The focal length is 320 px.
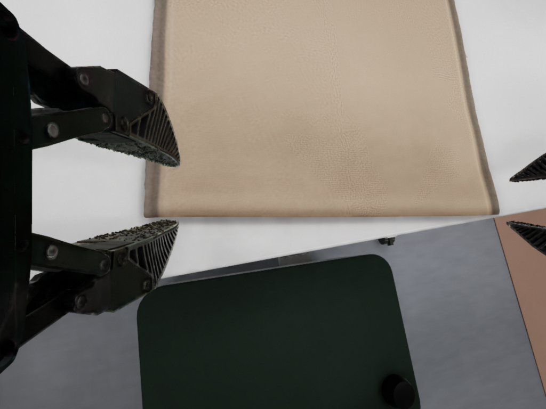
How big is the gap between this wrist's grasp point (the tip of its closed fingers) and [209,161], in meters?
0.058

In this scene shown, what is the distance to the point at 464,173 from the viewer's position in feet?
1.056

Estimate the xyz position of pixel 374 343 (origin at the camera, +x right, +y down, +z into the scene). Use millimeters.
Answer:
(239, 330, 748)

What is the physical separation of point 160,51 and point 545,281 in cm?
171.2

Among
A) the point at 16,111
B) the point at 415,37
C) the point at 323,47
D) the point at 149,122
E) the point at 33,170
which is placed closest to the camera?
the point at 16,111

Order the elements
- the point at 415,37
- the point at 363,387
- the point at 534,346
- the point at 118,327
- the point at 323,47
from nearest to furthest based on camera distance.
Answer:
1. the point at 323,47
2. the point at 415,37
3. the point at 363,387
4. the point at 118,327
5. the point at 534,346

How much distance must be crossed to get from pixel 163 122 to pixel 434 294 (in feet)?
4.191

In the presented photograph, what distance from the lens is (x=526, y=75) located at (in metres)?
0.389

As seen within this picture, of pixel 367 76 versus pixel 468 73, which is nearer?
pixel 367 76

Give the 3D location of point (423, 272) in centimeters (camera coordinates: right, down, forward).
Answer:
(57.0, 25.9, 119.6)

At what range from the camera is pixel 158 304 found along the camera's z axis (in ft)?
2.094

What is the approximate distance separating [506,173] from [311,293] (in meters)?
0.484

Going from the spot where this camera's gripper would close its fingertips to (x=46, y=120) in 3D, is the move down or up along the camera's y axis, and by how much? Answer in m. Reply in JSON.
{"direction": "up", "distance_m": 0.017}

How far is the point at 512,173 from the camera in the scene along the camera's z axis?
1.139ft

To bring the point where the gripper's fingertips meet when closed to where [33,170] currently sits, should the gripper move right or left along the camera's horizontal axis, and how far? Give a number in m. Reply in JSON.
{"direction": "left", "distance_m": 0.101}

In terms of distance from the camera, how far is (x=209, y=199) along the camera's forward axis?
0.242 metres

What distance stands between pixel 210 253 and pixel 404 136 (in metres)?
0.216

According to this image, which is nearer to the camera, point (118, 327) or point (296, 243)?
point (296, 243)

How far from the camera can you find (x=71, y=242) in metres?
0.217

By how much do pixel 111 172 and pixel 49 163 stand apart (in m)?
0.041

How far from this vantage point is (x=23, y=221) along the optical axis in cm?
7.0

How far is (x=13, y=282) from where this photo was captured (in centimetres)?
6.8

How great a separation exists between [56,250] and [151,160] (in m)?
0.097

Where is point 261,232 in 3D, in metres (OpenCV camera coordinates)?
(-0.010, 0.023, 0.255)

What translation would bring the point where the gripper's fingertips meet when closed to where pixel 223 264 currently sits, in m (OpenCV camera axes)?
(0.027, 0.053, 0.040)

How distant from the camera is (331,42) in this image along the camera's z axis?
1.018 ft

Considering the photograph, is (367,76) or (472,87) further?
(472,87)
